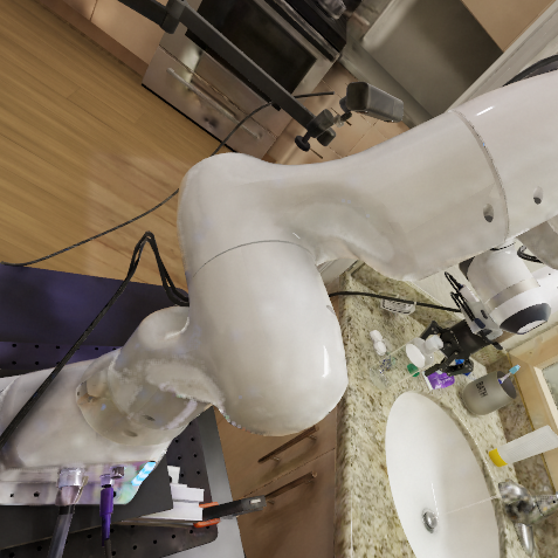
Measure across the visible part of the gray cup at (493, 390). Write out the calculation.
Real size ≈ 12.7 cm
Edge pixels: (465, 405), (511, 382)
Apparent size = √((511 - 465)² + (405 - 382)²) = 51 px
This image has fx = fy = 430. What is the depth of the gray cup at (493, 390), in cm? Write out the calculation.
Depth = focal length · real size / apparent size = 430 · 12.7 / 51 = 107.1 cm
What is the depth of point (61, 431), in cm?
42.9
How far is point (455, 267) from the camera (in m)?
1.042
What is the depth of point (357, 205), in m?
0.300
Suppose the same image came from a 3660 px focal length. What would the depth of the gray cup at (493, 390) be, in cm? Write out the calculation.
Depth = focal length · real size / apparent size = 3660 · 12.7 / 51 = 911.4 cm
